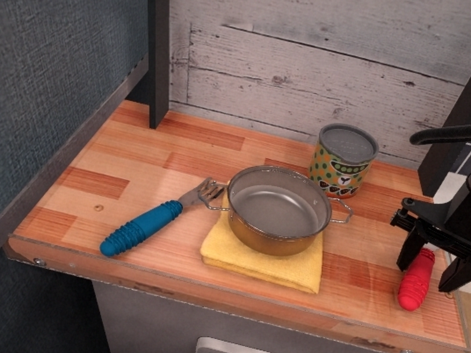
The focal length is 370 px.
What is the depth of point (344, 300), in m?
0.34
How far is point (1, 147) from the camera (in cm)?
29.8
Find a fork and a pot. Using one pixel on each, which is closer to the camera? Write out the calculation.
Fork: at (127, 240), depth ≈ 32.8 cm
Pot: at (274, 212), depth ≈ 38.5 cm
Depths: 32.8 < 38.5
Closer: fork
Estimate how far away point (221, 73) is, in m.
0.46
